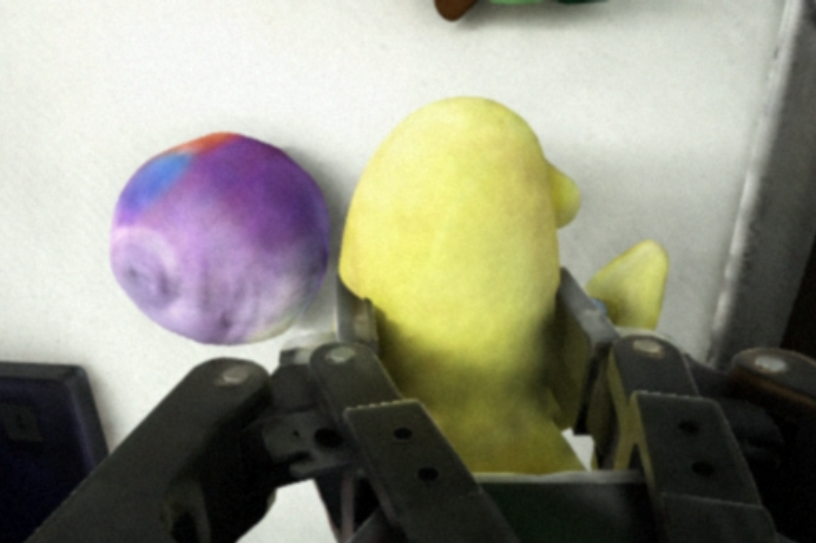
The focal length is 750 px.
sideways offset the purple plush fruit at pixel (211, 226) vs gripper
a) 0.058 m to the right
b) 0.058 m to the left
b
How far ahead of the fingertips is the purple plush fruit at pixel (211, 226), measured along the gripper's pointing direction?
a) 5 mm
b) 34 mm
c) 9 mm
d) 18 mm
b
